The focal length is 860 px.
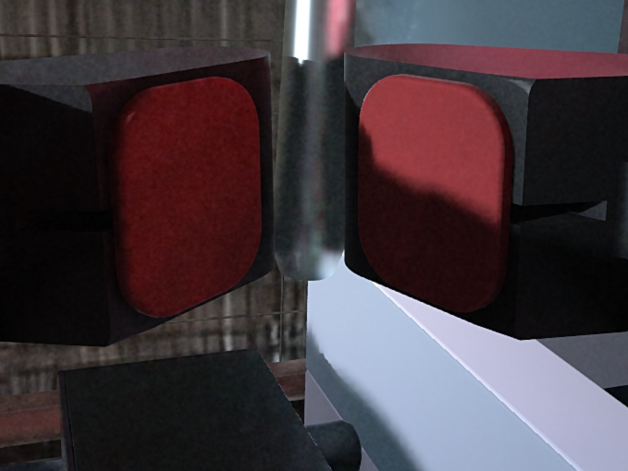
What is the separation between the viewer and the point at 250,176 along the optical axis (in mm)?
138

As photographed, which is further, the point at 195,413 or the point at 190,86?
the point at 195,413

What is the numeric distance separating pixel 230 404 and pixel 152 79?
23.7 cm

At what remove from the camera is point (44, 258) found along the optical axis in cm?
12.0

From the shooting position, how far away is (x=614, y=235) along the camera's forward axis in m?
0.122

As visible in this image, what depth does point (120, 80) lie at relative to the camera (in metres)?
0.116

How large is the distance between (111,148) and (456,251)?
51 millimetres

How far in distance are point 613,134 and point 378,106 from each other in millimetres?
35

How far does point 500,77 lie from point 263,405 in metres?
0.244

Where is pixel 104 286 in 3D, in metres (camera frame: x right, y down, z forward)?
(-0.029, 0.007, 0.121)

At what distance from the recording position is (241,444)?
312 millimetres

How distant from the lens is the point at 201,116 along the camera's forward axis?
0.126 meters

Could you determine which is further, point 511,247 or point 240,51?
point 240,51

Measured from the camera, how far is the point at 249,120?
5.31 inches

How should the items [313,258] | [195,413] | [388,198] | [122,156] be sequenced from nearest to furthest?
[122,156] → [388,198] → [313,258] → [195,413]

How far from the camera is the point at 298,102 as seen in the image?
0.506ft

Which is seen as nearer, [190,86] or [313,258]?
[190,86]

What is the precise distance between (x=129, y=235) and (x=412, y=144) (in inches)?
1.72

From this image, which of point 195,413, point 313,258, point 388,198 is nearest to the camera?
point 388,198

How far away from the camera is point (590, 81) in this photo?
11.4 cm

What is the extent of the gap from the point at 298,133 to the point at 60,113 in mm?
52

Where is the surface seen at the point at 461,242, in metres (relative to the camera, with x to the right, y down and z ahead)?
(0.021, 0.001, 0.125)

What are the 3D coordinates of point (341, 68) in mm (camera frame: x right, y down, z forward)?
(5, -30, 155)
